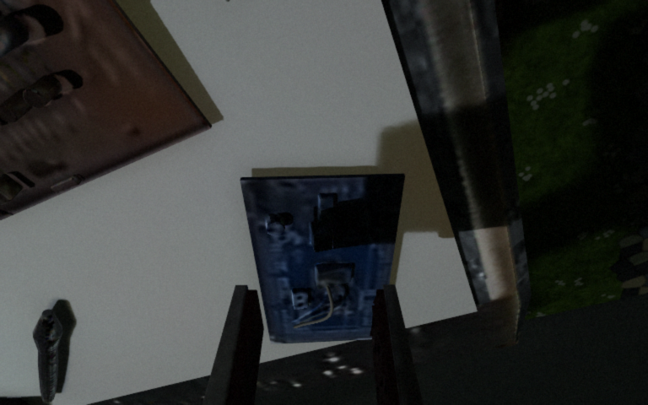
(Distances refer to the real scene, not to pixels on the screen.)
The vector from the spot at pixel 409,229 to the spot at pixel 200,322 has a length of 11.3 centimetres.
The z-distance from the camera to the blue circuit board located at 339,221 is 14.3 centimetres.
The range from the camera to the spot at pixel 191,236 is 15.5 centimetres.
Taking depth into account, the blue circuit board located at 339,221 and the spot at pixel 254,102 are 5.1 centimetres apart.
The depth of the spot at pixel 118,73 is 10.6 centimetres.
The spot at pixel 411,240 appears at a camera distance of 15.7 centimetres.
The straight-line distance between the spot at pixel 411,240 and the spot at pixel 118,73 is 11.5 centimetres.
The spot at pixel 200,322 sits 19.5 centimetres from the camera.
